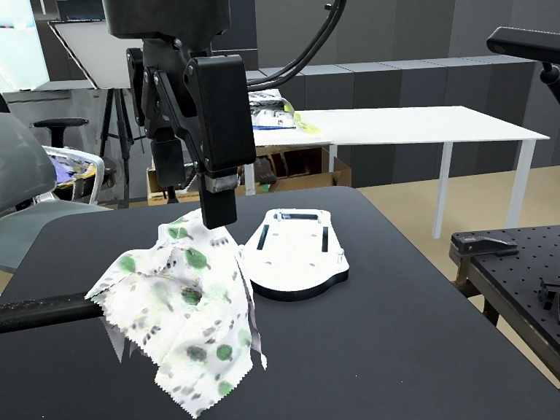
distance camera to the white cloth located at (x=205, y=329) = 12 inches
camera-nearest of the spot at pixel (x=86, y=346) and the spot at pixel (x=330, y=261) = The spot at pixel (x=86, y=346)
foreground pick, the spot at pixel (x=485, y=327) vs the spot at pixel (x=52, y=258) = The spot at pixel (x=485, y=327)
